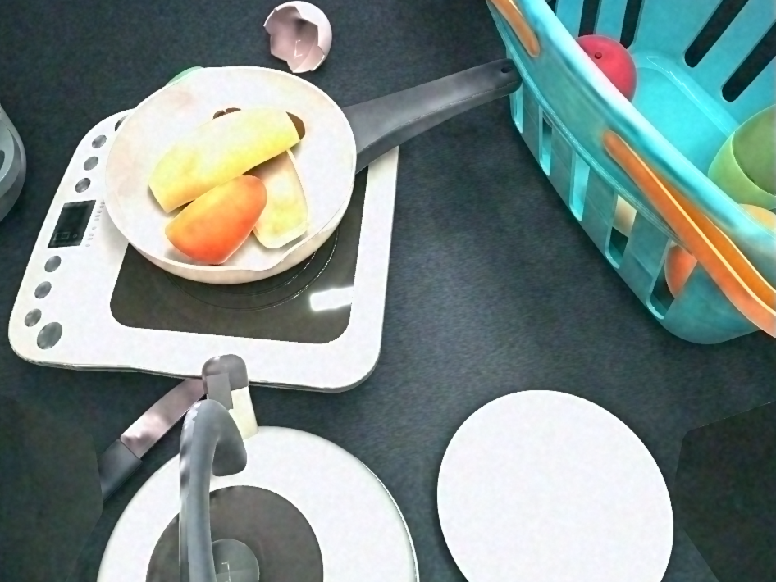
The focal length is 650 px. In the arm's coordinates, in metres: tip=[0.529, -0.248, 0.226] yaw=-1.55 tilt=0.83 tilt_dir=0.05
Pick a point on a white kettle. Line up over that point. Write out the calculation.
White kettle: pixel (353, 522)
Going straight down, the gripper lands at: (380, 567)
Offset right in the picture ≈ -0.010 m
Offset up in the picture ≈ 0.014 m
Picture right, in the arm's axes = (cos(yaw), sin(yaw)) = (cos(-1.55), sin(-1.55)) = (0.021, -1.000)
Picture up, in the arm's axes = (-sin(yaw), cos(yaw)) = (1.000, 0.021)
Move = offset right × picture right + offset up × picture up = -0.010 × (0.021, -1.000) + 0.014 × (1.000, 0.021) = (0.014, 0.010) m
Goal = tip + move = (0.529, -0.248) + (0.014, 0.010) = (0.543, -0.238) m
Distance to move = √(0.014² + 0.010²) = 0.017 m
Lined up before moving (within 0.02 m)? 0.017 < 0.02, so yes
